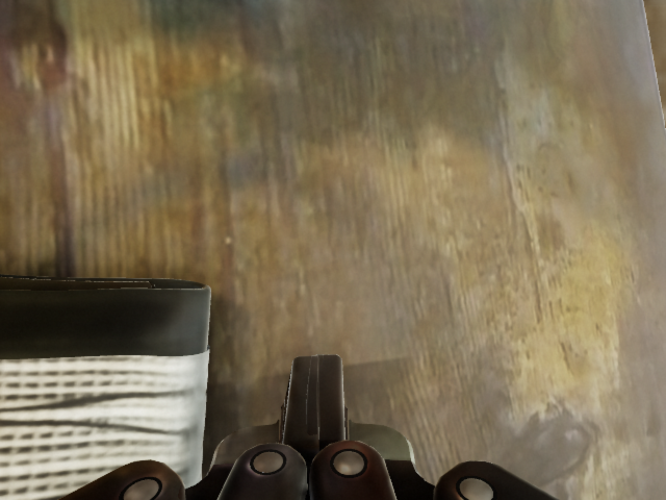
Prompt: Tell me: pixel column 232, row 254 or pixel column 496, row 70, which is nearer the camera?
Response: pixel column 232, row 254

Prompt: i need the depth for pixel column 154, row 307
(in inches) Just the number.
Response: 4.4

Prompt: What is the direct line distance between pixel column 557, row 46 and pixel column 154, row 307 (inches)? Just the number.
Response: 7.8

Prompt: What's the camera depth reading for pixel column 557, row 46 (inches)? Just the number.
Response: 8.3

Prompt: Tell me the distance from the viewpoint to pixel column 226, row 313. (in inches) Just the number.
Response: 5.5

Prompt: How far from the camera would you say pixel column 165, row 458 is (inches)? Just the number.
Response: 4.2

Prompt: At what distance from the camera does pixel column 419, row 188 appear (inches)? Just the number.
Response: 6.8

